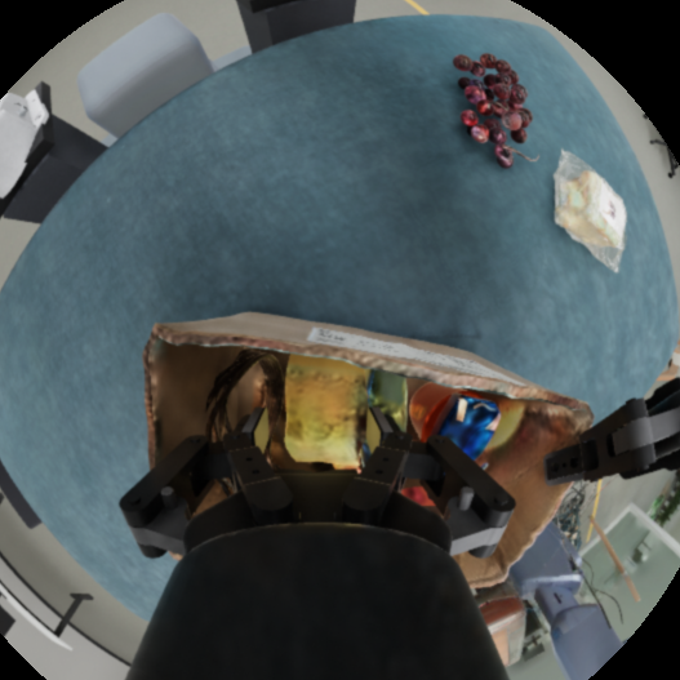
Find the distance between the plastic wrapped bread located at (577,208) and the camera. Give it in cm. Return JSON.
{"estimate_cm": 21.9}
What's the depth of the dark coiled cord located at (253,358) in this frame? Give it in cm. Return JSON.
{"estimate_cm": 19.0}
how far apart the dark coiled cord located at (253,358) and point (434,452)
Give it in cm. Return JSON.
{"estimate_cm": 13.2}
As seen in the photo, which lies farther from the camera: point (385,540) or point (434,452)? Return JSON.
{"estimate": "point (434,452)"}
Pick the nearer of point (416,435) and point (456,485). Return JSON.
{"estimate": "point (456,485)"}
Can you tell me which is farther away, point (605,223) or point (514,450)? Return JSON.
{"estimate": "point (605,223)"}
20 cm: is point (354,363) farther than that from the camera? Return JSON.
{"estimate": false}
